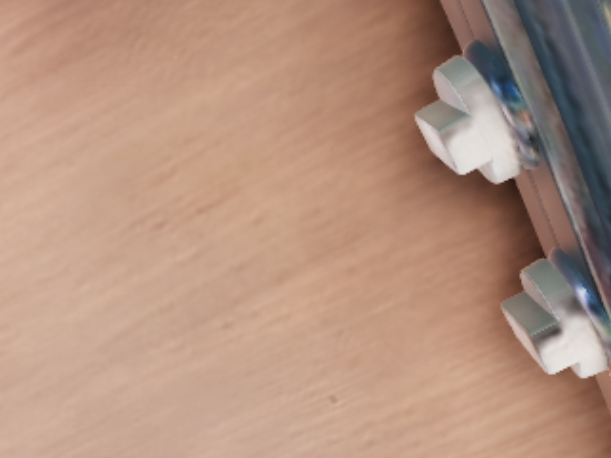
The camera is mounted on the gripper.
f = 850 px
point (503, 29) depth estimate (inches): 6.1
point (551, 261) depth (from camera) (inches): 7.4
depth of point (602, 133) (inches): 6.1
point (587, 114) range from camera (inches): 6.1
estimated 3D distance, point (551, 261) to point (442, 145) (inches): 1.7
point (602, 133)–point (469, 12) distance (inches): 1.3
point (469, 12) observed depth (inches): 6.5
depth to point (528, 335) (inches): 6.9
